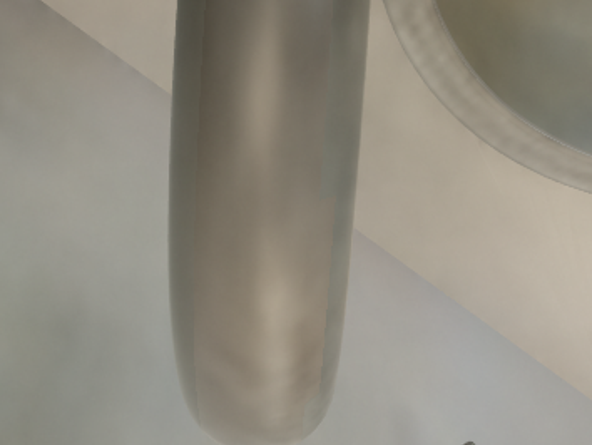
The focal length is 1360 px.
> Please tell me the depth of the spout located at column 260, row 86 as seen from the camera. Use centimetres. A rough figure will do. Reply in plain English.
Seen from the camera, the spout located at column 260, row 86 lies at a depth of 13 cm.
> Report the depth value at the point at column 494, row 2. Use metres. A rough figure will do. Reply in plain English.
The camera is separated from the point at column 494, row 2 by 0.32 m.
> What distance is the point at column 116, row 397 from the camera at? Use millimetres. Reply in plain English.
Measured from the camera, the point at column 116, row 397 is 252 mm away.
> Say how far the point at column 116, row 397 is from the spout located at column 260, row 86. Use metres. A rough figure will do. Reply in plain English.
The real-world distance between the point at column 116, row 397 and the spout located at column 260, row 86 is approximately 0.14 m.
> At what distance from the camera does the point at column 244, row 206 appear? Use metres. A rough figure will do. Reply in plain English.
Looking through the camera, the point at column 244, row 206 is about 0.13 m away.
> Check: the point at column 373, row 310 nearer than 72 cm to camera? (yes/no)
yes
